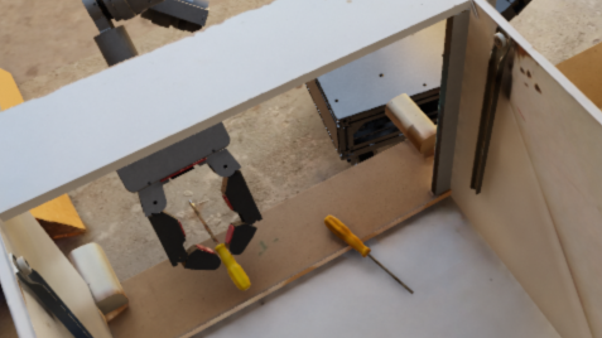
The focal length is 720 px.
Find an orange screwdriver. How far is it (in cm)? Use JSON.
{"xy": [341, 232], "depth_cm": 125.7}
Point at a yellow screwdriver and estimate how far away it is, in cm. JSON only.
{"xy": [244, 283], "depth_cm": 117.1}
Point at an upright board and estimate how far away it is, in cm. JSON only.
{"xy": [452, 97], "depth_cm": 111.2}
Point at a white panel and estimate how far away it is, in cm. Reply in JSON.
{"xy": [202, 68], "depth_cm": 88.6}
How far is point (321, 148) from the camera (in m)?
2.355
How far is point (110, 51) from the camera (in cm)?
107.8
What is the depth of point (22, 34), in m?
2.645
